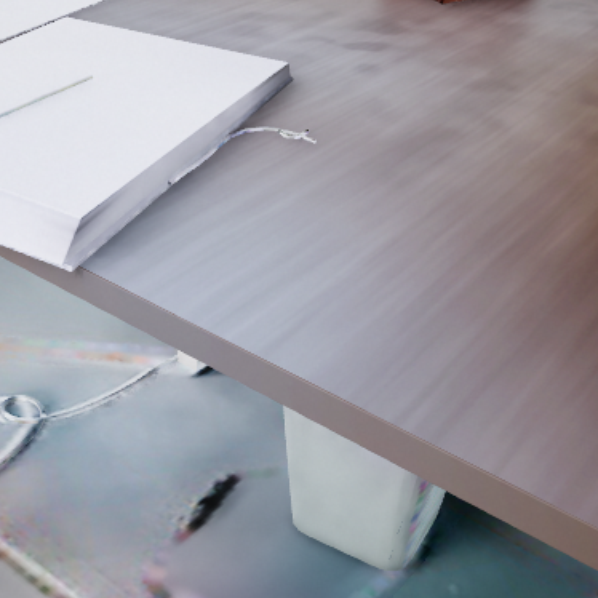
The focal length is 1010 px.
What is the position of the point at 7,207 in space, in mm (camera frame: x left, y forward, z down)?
(171, 579, -53)

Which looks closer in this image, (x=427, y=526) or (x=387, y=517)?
(x=387, y=517)

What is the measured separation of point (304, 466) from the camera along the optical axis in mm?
1342

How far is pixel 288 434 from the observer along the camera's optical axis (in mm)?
1331

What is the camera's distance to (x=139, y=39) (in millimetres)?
848

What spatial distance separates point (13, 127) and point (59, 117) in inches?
1.41

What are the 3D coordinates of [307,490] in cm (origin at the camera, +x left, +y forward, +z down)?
(-1.0, 137.1, 25.3)

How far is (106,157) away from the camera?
63.4cm

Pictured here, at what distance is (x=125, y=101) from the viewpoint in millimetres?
719

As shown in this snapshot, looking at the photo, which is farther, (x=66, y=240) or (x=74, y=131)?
(x=74, y=131)

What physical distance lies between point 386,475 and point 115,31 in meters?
0.65

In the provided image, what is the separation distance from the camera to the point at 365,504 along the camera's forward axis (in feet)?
4.32

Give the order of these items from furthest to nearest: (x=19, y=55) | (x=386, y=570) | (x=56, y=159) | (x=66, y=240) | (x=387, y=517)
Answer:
(x=386, y=570) → (x=387, y=517) → (x=19, y=55) → (x=56, y=159) → (x=66, y=240)

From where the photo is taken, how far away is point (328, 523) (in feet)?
4.57

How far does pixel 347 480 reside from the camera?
1.30 meters

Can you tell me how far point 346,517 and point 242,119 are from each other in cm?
73.7

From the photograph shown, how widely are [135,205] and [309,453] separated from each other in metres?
0.74
